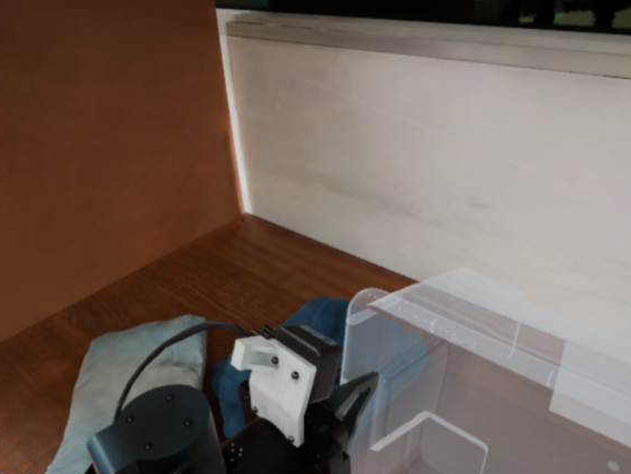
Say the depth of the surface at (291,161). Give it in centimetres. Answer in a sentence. The depth is 98.6 cm.
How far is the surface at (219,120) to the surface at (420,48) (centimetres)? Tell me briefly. Straight line: 44.1 cm.
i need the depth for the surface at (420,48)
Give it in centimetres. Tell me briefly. Depth: 71.3 cm.
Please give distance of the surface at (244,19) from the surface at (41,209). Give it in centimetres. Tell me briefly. 44.9 cm or so.
